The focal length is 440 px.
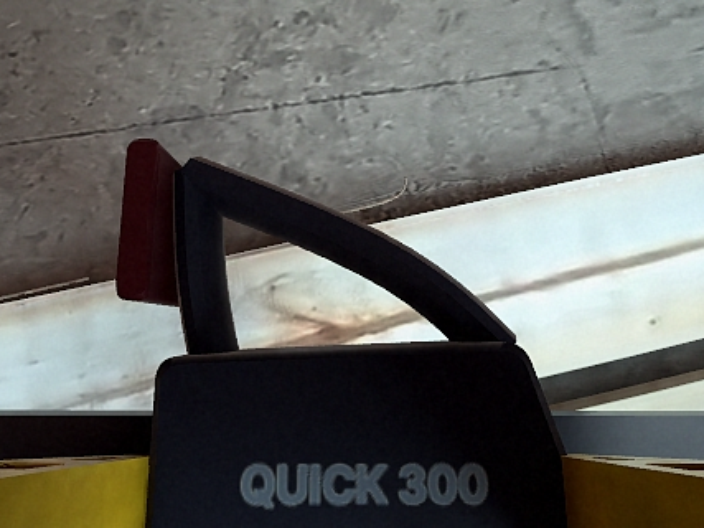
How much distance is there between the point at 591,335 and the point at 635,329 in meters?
0.02

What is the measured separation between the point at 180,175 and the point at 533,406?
3.06 inches

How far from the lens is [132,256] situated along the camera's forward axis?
7.9cm

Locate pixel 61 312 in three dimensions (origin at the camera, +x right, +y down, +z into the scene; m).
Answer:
(-0.119, 0.020, 0.179)

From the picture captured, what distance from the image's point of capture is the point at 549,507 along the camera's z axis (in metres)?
0.07

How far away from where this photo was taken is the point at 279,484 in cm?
7.3

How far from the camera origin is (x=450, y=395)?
76mm

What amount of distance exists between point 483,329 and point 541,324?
0.384 feet

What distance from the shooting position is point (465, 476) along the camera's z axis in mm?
74

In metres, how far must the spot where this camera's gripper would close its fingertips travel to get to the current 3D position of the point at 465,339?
0.04

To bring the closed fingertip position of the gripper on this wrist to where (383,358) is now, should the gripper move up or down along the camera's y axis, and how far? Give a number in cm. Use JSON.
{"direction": "up", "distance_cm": 2.5}

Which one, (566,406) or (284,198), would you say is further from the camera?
(566,406)

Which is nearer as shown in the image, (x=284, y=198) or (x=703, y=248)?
(x=284, y=198)

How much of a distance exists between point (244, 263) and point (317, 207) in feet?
0.35

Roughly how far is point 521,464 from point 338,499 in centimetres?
3.2

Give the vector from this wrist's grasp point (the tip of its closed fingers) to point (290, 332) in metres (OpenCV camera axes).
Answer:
(-0.025, -0.013, 0.099)

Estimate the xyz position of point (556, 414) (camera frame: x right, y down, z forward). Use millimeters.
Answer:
(40, 30, 86)

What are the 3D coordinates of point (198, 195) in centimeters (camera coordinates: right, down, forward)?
(-3.0, -1.3, 8.6)

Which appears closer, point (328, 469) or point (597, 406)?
point (328, 469)

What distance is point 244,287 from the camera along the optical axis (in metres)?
0.18

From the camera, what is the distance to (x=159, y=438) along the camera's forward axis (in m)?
0.07

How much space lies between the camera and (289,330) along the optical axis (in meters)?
0.18

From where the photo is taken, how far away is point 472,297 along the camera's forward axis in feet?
0.28

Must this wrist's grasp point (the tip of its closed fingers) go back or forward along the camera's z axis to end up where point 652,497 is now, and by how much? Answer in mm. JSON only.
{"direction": "back", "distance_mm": 28}
